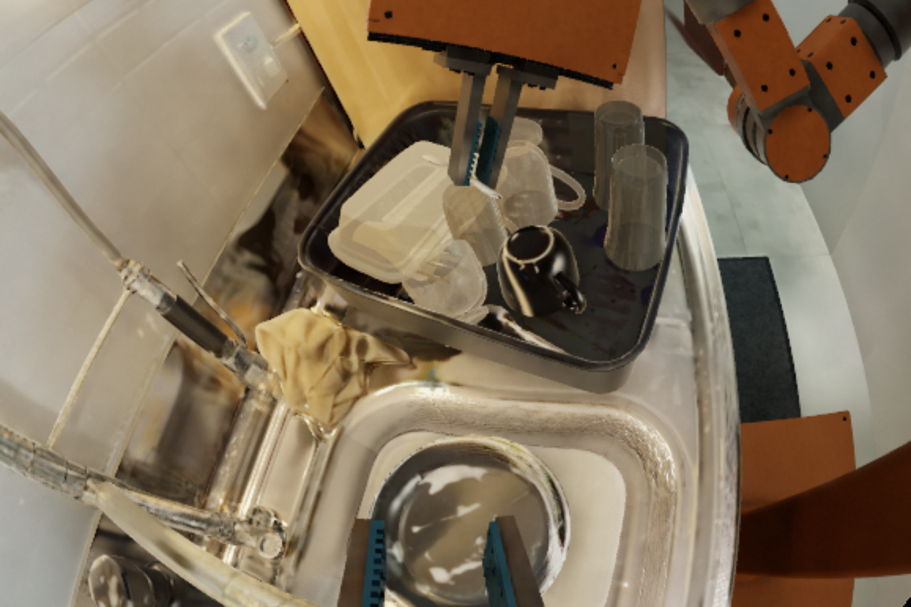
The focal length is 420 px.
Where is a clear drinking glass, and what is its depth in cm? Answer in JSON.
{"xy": [643, 212], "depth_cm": 33.8}
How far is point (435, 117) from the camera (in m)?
0.583
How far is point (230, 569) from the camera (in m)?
0.153
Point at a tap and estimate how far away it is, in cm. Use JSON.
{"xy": [178, 552], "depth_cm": 15.9}
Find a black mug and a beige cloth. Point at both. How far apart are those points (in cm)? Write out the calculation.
Black mug: at (541, 257), depth ≈ 37.0 cm
Beige cloth: at (347, 357), depth ≈ 47.5 cm
Offset across the image ≈ 22.7 cm
Depth offset = 47.5 - 37.0 = 10.5 cm
Straight-line distance = √(offset across the image² + depth offset²) = √(22.7² + 10.5²) = 25.0 cm
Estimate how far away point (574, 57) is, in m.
0.211
